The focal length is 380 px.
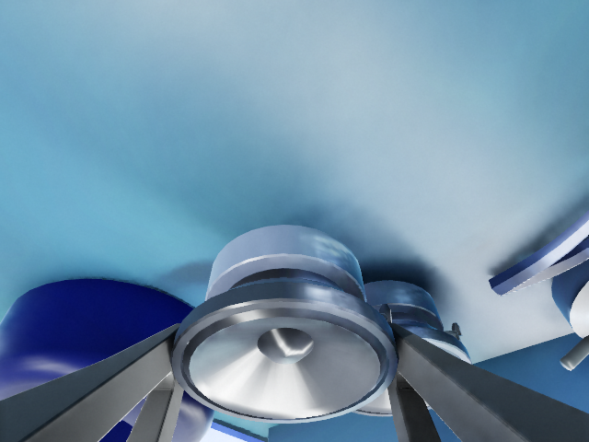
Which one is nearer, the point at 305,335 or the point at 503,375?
the point at 305,335

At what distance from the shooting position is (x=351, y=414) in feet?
0.75

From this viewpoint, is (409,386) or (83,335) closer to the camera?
(409,386)

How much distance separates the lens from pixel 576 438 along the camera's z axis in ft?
0.16

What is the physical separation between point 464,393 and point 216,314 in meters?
0.05

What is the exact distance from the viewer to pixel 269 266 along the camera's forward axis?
0.337ft

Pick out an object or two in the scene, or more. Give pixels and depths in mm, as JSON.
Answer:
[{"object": "speaker", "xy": [306, 294], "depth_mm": 83}]

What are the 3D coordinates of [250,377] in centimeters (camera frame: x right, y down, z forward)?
(-1.3, 4.6, 11.1)

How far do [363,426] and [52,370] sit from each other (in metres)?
0.17

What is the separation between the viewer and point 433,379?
7.6 centimetres

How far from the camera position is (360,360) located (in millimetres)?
101

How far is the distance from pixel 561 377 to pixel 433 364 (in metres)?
0.15

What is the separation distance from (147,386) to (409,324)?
9.6 cm

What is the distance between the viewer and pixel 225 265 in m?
0.11

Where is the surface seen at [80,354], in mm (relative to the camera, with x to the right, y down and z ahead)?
(-78, 49, 139)

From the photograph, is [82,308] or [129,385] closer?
[129,385]

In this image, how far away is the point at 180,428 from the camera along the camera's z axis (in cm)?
16.4

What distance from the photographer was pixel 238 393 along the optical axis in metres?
0.11
